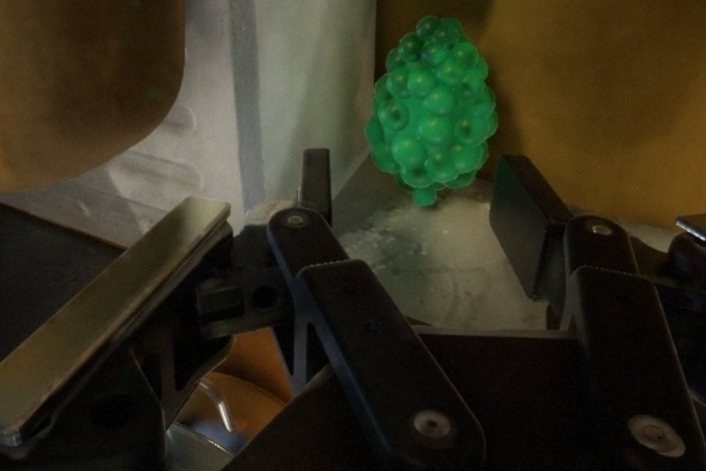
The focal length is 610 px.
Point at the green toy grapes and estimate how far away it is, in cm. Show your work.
Pixel: (412, 134)
Edge pixels: (381, 169), (483, 60)
Apparent size = √((483 - 381)² + (169 - 60)²) = 149 px
True size ≈ 4.9 cm
Distance = focal length · true size / apparent size = 610 · 4.9 / 149 = 20.1 cm
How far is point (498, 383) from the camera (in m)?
0.09
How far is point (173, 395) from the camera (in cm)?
10.7
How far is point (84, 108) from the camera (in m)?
0.11
